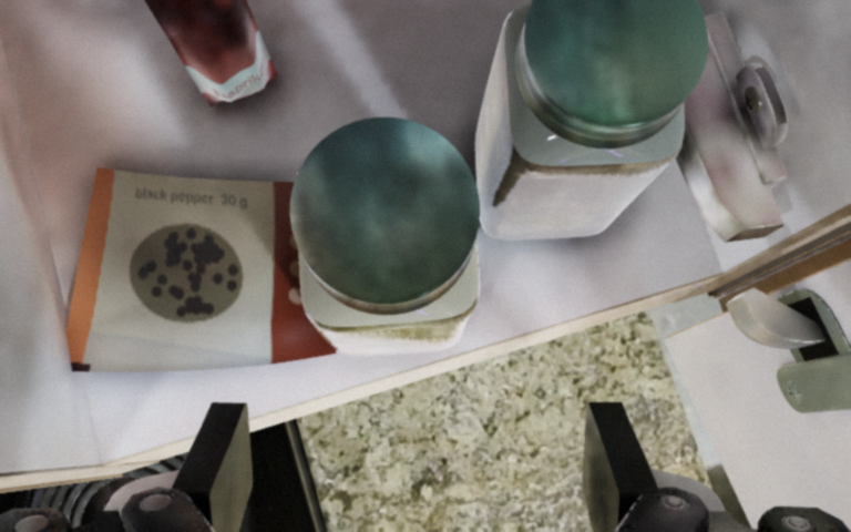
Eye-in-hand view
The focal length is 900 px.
Of the jar at column 560, row 153 and pixel column 544, row 216, the one with less distance to the fingertips is the jar at column 560, row 153.
Projected onto the approach axis, the distance from the fingertips to pixel column 718, row 413 comes to 13 centimeters.
In the pointing direction, the distance still to close between the jaws and pixel column 282, row 85 is 15 centimeters.
Along its own axes, the gripper should go toward pixel column 282, row 85 by 5 centimeters left and 5 centimeters up.
